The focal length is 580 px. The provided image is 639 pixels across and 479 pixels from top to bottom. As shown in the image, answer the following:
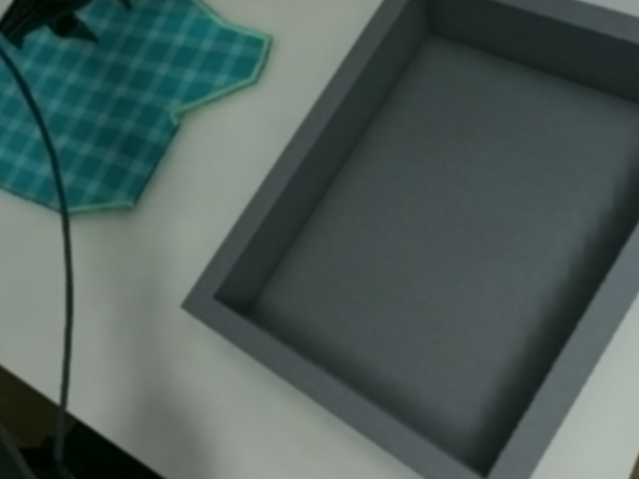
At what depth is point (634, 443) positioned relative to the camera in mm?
436

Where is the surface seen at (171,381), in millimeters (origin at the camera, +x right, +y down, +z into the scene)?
(-146, 140, 553)

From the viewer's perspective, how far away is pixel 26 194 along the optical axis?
26.72 inches

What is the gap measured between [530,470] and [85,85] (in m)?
0.639

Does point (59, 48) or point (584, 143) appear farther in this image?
point (59, 48)

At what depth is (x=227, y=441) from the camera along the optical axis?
517mm

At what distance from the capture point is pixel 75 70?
0.723 metres

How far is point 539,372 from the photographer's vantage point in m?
0.466

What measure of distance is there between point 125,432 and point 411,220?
0.341 m

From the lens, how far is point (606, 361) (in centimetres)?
46.0

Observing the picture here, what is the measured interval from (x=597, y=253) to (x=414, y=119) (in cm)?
20.6

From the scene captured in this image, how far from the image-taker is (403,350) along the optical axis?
50.0cm

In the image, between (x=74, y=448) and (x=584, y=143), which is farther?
(x=74, y=448)

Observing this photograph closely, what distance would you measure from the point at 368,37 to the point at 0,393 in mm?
1438

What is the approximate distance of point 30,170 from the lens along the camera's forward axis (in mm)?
689

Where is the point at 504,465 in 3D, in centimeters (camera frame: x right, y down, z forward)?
(12.2, 15.1, 38.3)
